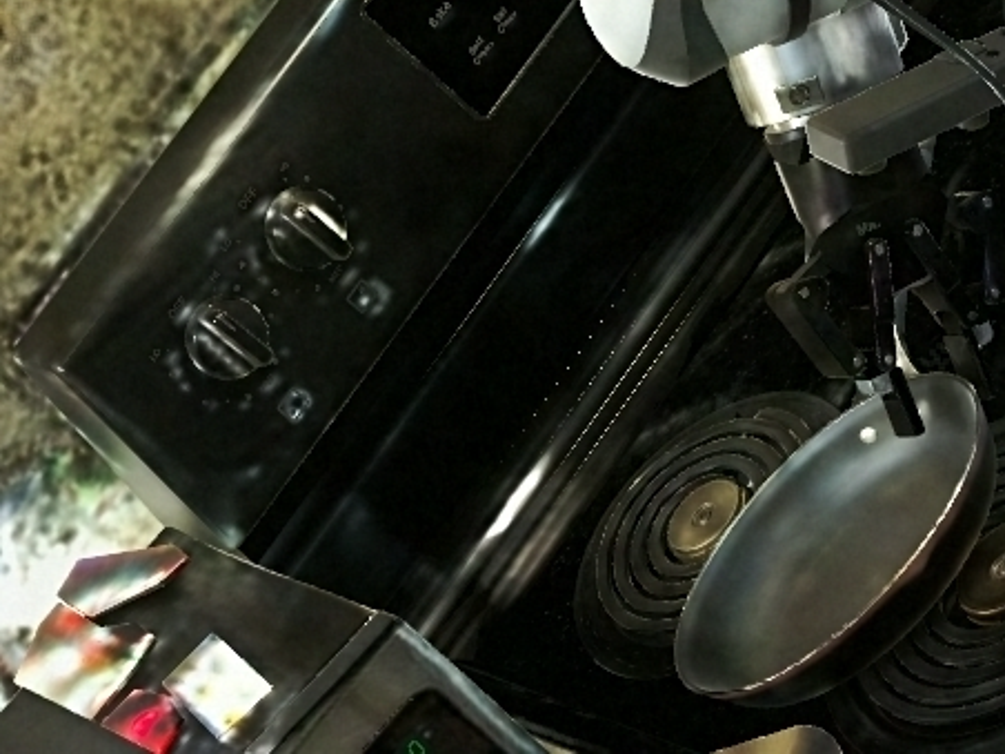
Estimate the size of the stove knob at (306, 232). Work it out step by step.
Real span ≈ 4.7 cm
Opposite edges: (291, 187), (318, 268)
Span in the image = √((318 − 291)² + (268 − 187)²) = 85 px
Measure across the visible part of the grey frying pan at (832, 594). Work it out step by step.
Real span ≈ 21.3 cm
Opposite edges: (731, 702), (966, 380)
Span in the image = √((966 − 731)² + (702 − 380)²) = 399 px
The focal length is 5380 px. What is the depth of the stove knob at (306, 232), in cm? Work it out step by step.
Depth = focal length × real span ÷ span in the image = 5380 × 4.7 ÷ 85 = 297.5 cm
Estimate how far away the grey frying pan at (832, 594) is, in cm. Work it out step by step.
Depth = focal length × real span ÷ span in the image = 5380 × 21.3 ÷ 399 = 287.2 cm
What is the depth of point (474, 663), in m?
2.999
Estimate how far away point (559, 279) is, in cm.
308.0
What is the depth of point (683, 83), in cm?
264.4
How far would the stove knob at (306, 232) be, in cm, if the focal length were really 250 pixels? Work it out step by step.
Depth = focal length × real span ÷ span in the image = 250 × 4.7 ÷ 85 = 13.8 cm
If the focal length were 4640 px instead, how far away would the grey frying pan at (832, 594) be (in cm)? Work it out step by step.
Depth = focal length × real span ÷ span in the image = 4640 × 21.3 ÷ 399 = 247.7 cm
